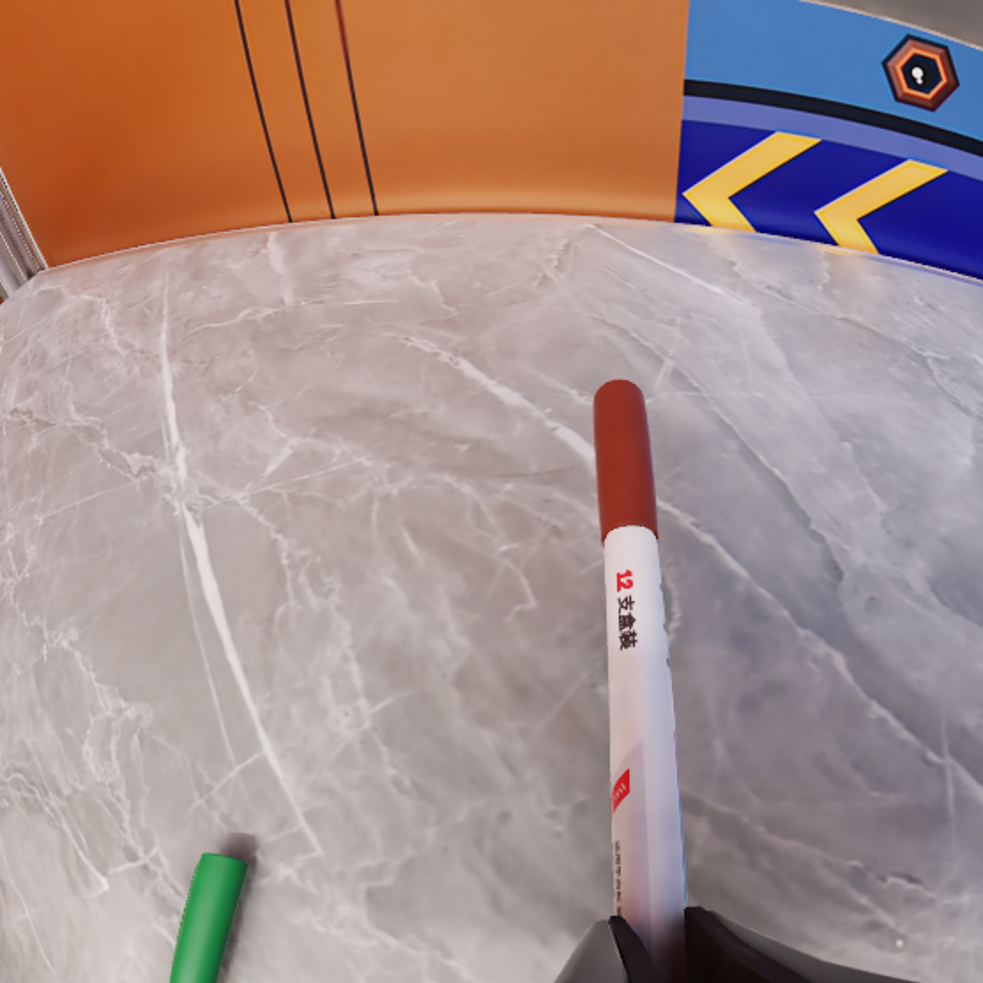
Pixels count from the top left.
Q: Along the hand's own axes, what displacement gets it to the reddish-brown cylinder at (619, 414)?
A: 0.1 centimetres left / 8.8 centimetres up / 5.2 centimetres forward
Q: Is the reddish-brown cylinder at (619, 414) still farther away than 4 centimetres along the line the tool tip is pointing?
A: yes
